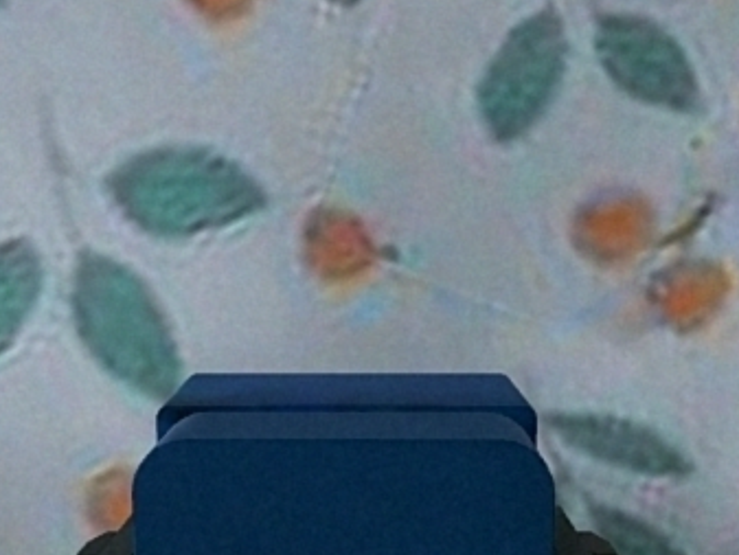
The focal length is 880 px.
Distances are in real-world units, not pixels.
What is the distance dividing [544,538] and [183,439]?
0.06 metres

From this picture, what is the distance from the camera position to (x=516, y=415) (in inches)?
5.62

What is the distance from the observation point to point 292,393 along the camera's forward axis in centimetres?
15.3

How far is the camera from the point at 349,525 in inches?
4.99

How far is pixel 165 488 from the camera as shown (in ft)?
0.41

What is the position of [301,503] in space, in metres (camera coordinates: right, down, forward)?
(-0.010, 0.034, 0.127)

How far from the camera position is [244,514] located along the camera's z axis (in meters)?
0.13

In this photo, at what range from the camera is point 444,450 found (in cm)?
12.6

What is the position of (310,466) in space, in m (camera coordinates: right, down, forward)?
(-0.009, 0.028, 0.126)

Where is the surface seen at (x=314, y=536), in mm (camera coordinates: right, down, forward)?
(-8, 39, 127)

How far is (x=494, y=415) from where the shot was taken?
141 mm

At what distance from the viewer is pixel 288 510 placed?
12.7 cm

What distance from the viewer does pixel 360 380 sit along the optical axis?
0.542 feet
